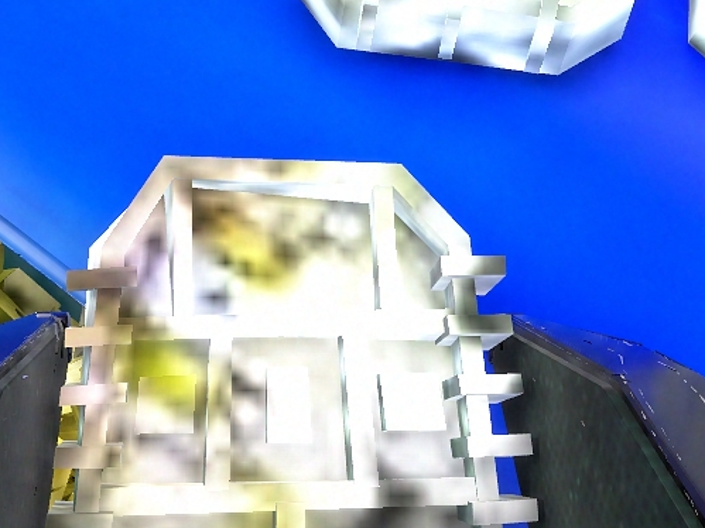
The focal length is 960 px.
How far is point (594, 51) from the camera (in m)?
0.133
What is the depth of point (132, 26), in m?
0.148
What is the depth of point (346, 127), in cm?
13.9
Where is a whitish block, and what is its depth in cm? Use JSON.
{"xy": [358, 387], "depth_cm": 9.3}
